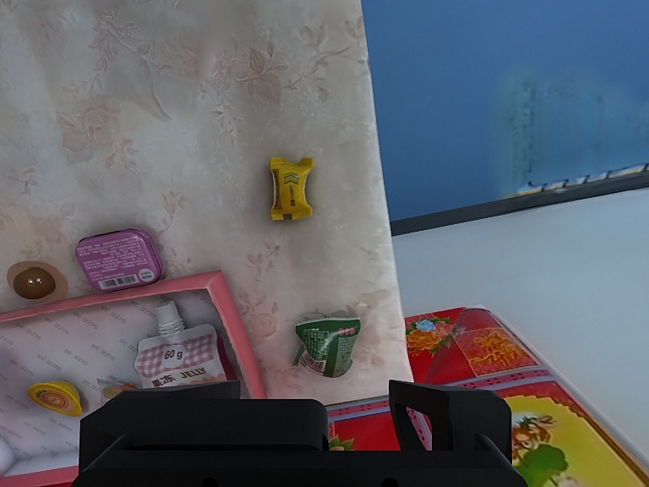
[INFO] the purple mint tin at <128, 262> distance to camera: 9 inches.
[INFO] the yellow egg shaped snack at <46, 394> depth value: 11 inches.
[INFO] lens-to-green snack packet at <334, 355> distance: 10 inches.
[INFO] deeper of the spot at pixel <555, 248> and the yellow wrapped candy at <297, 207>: The spot at pixel <555, 248>.
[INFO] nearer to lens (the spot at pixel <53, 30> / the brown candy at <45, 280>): The spot at pixel <53, 30>.
